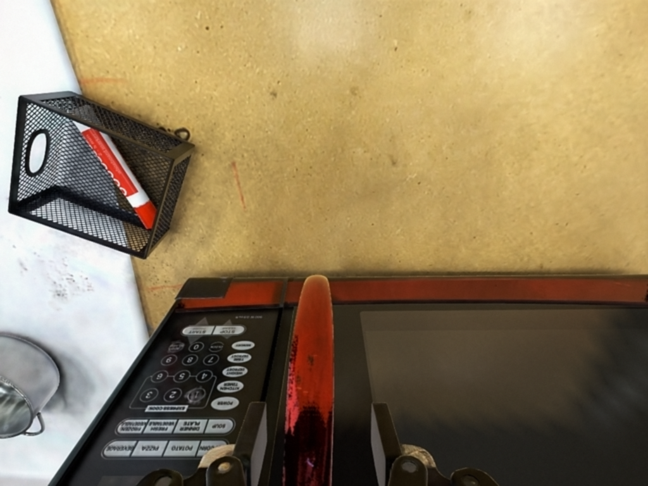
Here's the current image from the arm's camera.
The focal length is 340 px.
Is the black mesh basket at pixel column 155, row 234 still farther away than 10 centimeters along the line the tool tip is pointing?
Yes
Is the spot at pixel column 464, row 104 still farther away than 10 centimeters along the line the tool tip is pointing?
Yes
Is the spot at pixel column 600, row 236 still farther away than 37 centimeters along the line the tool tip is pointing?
No
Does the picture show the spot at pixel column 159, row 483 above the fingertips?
No.
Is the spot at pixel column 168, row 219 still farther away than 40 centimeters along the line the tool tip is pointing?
No
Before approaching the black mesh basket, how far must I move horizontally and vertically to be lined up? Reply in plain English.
Move the gripper 14.9 centimeters left and 7.6 centimeters up.
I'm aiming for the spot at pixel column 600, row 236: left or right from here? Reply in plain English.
Should be right.
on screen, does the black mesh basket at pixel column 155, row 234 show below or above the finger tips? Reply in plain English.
In the photo, the black mesh basket at pixel column 155, row 234 is above the finger tips.
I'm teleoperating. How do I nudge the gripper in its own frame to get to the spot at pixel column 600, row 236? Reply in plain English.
In the gripper frame, the offset from the fingertips to the spot at pixel column 600, row 236 is 29.1 centimeters right, 6.9 centimeters up and 20.1 centimeters forward.
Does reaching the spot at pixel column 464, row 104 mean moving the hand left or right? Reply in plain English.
Hmm, right.
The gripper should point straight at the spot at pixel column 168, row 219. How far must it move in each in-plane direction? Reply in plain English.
Translate 15.2 centimeters left and 8.7 centimeters up.
